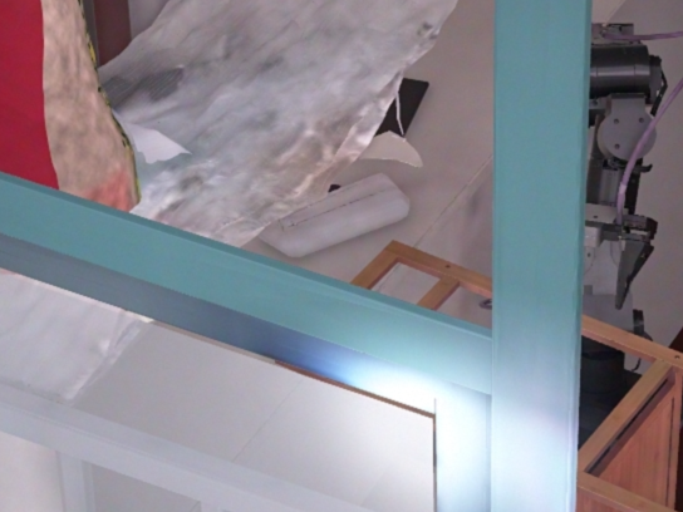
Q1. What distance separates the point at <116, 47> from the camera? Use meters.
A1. The camera is 2.9m from the point at <116, 47>.

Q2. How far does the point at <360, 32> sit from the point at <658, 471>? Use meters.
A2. Just about 0.6m.

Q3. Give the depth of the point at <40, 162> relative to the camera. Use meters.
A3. Roughly 2.6m.

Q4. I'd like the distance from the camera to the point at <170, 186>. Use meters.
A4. Its depth is about 2.7m.

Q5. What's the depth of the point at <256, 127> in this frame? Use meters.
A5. Maybe 2.8m.

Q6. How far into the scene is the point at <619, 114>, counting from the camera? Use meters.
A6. Roughly 3.0m from the viewpoint.

